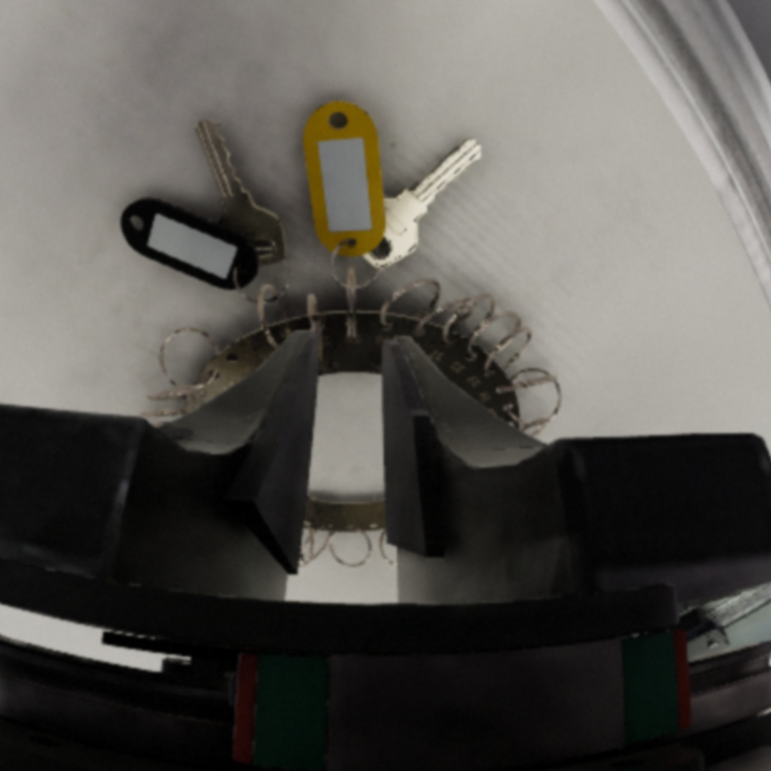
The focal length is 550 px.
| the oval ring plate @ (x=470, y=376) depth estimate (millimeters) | 198 |
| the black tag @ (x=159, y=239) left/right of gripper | left |
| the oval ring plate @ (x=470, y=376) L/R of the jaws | right |
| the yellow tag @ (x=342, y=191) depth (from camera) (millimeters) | 161 |
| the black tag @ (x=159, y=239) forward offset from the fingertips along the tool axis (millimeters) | 36 |
